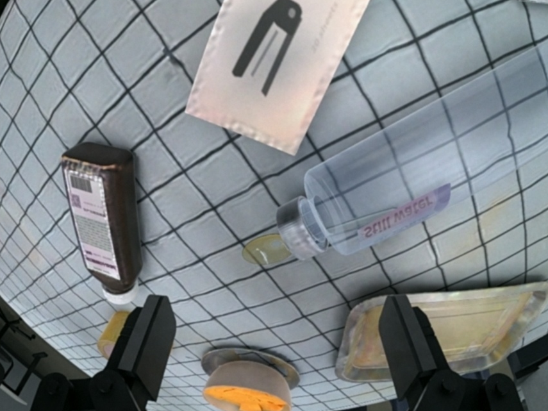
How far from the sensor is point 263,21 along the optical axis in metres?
0.118

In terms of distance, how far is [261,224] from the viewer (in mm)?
246

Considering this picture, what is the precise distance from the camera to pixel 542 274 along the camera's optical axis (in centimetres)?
24.5

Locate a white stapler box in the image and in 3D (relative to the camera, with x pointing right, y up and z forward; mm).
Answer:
(279,84), at (2, 56, 133)

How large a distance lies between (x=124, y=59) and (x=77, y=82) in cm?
5.2

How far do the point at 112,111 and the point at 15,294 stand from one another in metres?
0.499

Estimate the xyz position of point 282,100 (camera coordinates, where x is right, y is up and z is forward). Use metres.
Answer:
(0.004, 0.049, 0.137)

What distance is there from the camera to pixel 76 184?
20.4 cm

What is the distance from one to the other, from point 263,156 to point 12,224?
1.218 ft

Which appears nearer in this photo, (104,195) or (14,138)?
(104,195)

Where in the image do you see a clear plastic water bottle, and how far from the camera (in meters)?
(493, 111), 0.125 meters

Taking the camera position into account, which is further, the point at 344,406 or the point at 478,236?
the point at 344,406

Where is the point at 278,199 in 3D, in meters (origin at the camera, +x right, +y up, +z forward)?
(0.003, 0.004, 0.233)

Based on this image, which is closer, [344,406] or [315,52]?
[315,52]

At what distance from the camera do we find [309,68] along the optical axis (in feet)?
0.418

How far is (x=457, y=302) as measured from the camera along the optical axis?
0.271 meters

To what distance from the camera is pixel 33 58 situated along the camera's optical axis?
185 mm

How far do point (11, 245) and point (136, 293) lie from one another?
0.255m

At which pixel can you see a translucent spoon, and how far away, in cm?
(255, 248), 25.6 cm

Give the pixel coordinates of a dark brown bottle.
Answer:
(101, 208)

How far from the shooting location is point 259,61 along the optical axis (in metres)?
0.128
